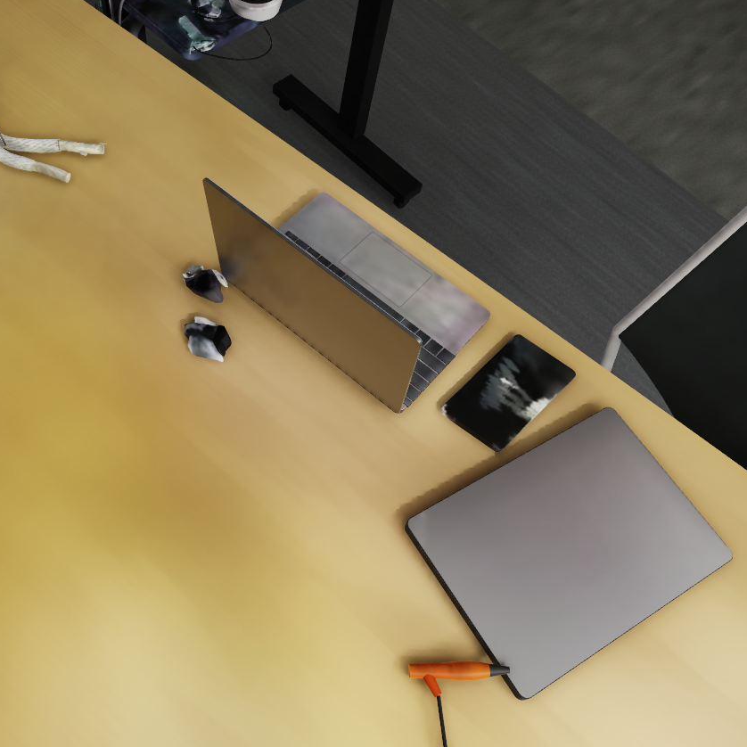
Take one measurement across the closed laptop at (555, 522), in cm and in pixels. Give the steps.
Actual span ≈ 23.6 cm
Opposite edges: (513, 459), (627, 631)
Span in pixels = √((627 - 513)² + (631 - 459)²) = 206 px
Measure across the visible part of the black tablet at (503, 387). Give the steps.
Actual span ≈ 9.5 cm
Opposite edges: (483, 367), (533, 418)
Span in pixels = √((533 - 483)² + (418 - 367)²) = 71 px
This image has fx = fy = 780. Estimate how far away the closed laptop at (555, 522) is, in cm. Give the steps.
Depth = focal length · actual span / span in pixels = 780 · 23.6 / 206 = 89.4 cm
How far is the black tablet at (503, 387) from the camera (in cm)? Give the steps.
Depth = focal length · actual span / span in pixels = 780 · 9.5 / 71 = 104.4 cm
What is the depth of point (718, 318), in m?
1.17
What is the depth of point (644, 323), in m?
1.29
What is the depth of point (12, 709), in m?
0.81
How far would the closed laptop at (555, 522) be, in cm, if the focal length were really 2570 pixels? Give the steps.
Depth = focal length · actual span / span in pixels = 2570 · 23.6 / 206 = 294.4 cm
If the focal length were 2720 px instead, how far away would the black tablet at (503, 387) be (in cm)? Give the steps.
Depth = focal length · actual span / span in pixels = 2720 · 9.5 / 71 = 363.9 cm
